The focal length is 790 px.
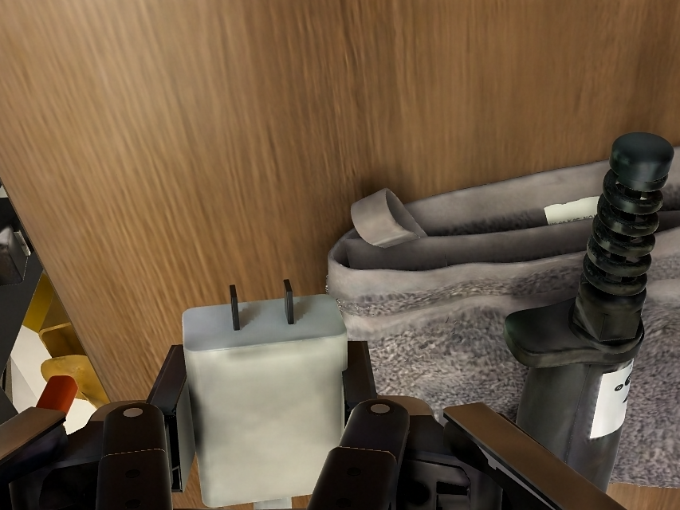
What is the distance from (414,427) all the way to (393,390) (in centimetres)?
20.8

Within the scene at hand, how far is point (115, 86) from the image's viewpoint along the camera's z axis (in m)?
0.284

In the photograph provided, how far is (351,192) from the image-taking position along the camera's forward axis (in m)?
0.319

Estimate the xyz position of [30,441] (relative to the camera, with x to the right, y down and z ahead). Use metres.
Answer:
(-0.058, 0.035, 0.147)

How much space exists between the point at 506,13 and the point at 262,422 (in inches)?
6.59

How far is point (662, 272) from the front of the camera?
1.061 feet

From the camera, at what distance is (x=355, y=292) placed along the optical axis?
321 millimetres

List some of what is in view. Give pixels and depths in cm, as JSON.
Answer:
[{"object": "white charger", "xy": [252, 413], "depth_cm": 18.5}]

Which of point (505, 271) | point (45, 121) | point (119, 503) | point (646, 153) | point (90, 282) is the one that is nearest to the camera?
point (119, 503)

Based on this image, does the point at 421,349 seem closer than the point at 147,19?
No

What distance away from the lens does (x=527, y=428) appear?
1.139 feet

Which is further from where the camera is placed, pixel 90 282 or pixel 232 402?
pixel 90 282

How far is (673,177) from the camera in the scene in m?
0.316

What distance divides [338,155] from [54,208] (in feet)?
0.384

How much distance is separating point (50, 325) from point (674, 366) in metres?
0.881

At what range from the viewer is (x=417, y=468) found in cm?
15.5

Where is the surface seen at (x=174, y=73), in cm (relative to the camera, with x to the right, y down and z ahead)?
(-5.9, -6.5, 28.2)

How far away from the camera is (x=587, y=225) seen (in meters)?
0.325
